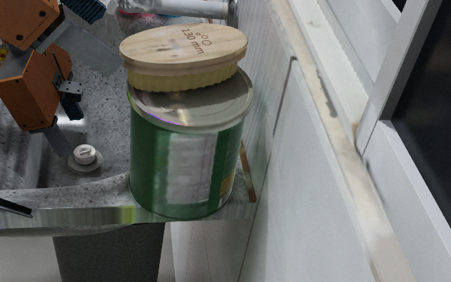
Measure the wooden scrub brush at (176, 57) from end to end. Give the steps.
Physical size ≈ 12.8 cm
Opposite edges: (123, 66), (247, 46)
Size in pixels = sqrt((247 - 123)^2 + (66 - 46)^2) = 126 px
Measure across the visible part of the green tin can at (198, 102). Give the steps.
Physical size ≈ 12.3 cm
Opposite edges: (135, 111), (253, 95)
Size in pixels = sqrt((253 - 135)^2 + (111 - 95)^2) = 119 px
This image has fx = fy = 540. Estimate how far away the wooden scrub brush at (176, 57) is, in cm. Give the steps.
Distance from the camera = focal length * physical size / size in pixels = 540 * 12.8 / 126 = 54.9 cm
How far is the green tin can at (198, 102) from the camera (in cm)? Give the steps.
Distance from the camera = focal length * physical size / size in pixels = 540 * 12.3 / 119 = 55.8 cm
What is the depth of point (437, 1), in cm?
31.9
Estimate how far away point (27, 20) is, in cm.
40.5
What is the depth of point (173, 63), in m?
0.516
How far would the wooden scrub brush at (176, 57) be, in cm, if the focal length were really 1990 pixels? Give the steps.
Distance from the camera = focal length * physical size / size in pixels = 1990 * 12.8 / 126 = 202.2 cm
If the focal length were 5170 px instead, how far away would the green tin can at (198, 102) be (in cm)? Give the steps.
Distance from the camera = focal length * physical size / size in pixels = 5170 * 12.3 / 119 = 534.4 cm
